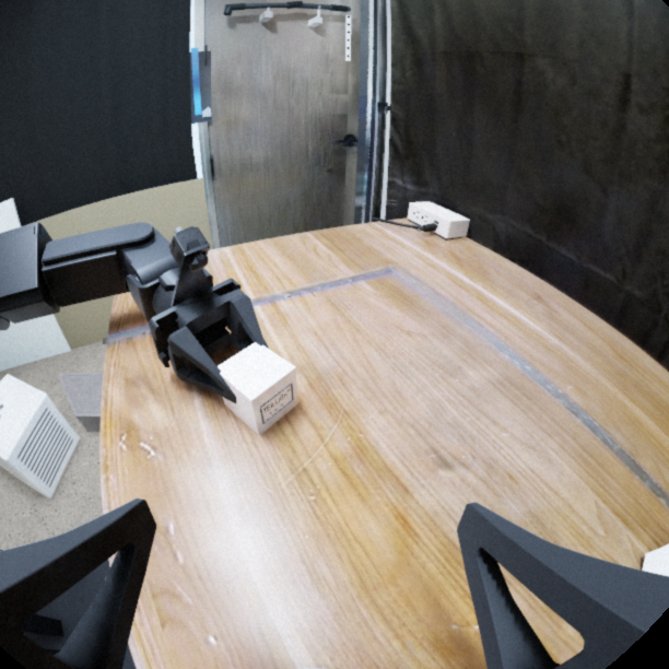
range to the white power outlet box at (455,227): 63.8 cm
nearest to cam (the air cleaner at (24,419)|the small white box at (266,389)): the small white box
the point at (278,360) depth value: 27.6 cm
the point at (92,139) z distance from camera: 100.2 cm
the point at (283,307) camera depth: 42.8 cm
